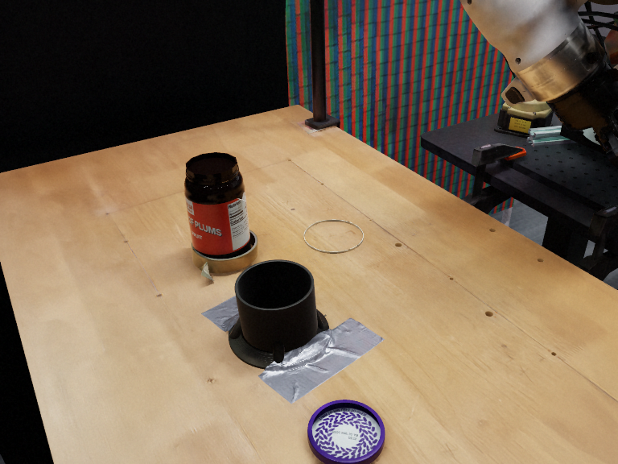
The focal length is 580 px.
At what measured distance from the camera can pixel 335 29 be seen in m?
1.44

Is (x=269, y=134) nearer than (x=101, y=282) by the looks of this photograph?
No

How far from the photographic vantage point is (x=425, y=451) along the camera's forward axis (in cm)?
48.4

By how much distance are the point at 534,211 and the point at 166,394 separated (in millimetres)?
2233

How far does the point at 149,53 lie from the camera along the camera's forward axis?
1.08 m

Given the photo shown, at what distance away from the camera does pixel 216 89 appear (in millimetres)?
1228

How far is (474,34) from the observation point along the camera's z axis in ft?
5.46

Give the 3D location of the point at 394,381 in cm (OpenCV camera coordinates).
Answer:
(8.1, 14.2, 55.0)

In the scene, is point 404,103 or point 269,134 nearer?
point 269,134

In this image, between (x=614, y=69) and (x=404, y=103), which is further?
(x=404, y=103)

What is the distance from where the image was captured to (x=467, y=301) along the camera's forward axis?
647 millimetres

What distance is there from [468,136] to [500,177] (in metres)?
0.17

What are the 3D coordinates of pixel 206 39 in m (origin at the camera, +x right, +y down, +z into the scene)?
(-0.206, -0.386, 1.165)

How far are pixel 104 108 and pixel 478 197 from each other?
688mm

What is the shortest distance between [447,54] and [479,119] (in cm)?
59.3

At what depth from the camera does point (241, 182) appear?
672 millimetres

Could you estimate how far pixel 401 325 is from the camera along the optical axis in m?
0.62
